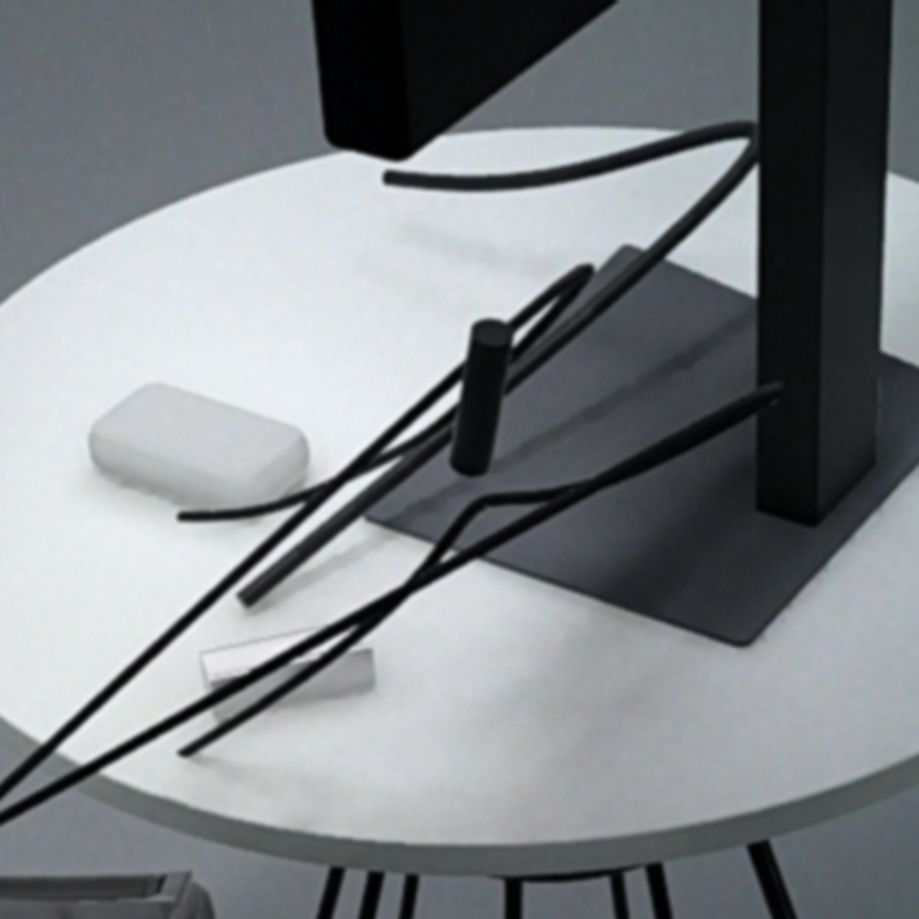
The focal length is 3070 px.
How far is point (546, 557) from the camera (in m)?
1.343
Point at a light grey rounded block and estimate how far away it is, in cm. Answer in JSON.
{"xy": [168, 433], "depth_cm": 142.0}
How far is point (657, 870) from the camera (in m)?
1.496
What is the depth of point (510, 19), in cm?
106.5
